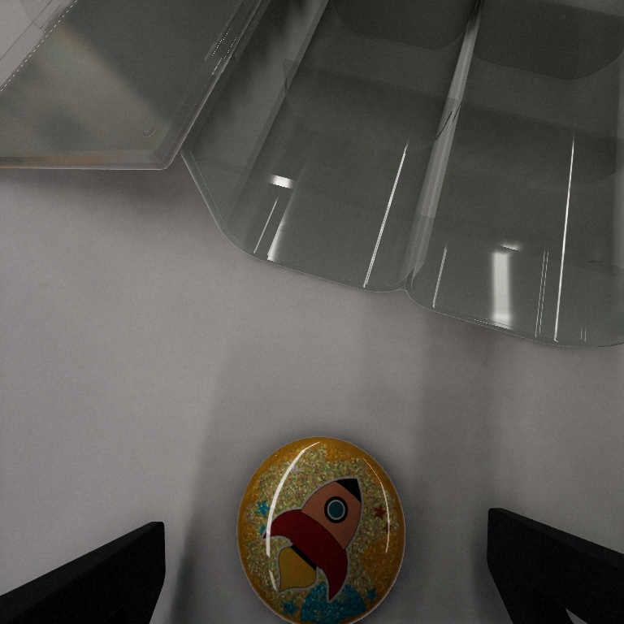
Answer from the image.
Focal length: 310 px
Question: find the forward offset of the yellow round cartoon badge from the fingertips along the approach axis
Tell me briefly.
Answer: Around 0.3 inches to go.

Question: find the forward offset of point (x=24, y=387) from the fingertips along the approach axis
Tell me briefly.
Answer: Around 1.0 inches to go.

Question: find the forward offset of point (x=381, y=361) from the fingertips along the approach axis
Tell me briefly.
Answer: Around 1.2 inches to go.

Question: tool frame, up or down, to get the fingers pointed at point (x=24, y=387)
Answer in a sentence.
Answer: The gripper should go up.

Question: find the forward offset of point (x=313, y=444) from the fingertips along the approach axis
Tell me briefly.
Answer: Around 0.6 inches to go.

